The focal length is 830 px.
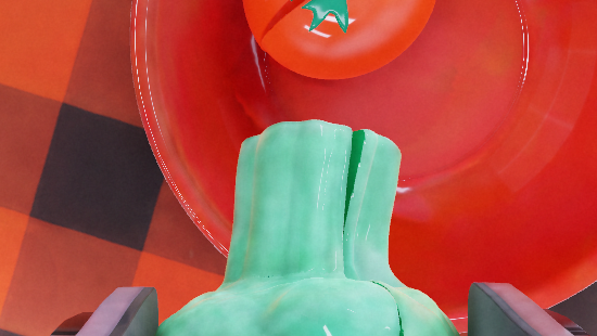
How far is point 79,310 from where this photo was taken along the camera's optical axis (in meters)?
0.28

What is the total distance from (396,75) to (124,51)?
3.57 inches

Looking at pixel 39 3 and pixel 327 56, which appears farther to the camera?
pixel 39 3

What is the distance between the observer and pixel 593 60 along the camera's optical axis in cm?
26.5

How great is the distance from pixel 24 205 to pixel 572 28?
0.19 meters

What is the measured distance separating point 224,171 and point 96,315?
131 millimetres

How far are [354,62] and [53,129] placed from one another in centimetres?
10.7

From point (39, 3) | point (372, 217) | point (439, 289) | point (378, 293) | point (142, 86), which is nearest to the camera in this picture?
point (378, 293)

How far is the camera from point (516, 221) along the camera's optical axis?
0.858 ft

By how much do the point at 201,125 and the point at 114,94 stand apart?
0.04m

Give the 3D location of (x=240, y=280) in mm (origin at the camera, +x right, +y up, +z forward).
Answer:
(-10, -18, 136)

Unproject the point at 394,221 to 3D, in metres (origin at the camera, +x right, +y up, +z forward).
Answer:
(0.031, -0.018, 0.272)

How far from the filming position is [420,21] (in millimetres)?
239

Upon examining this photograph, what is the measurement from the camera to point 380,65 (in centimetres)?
24.5

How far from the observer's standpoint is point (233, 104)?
0.27m

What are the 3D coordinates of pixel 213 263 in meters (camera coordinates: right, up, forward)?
(-0.029, -0.033, 0.282)

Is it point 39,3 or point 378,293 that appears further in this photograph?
point 39,3

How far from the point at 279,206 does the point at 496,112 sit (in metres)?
0.16

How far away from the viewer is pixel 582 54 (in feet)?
0.88

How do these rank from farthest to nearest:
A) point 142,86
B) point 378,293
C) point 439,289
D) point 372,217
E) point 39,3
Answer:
point 39,3
point 439,289
point 142,86
point 372,217
point 378,293

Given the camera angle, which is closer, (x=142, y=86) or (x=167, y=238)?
(x=142, y=86)

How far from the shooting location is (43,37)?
10.76 inches

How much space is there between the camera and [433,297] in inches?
9.43
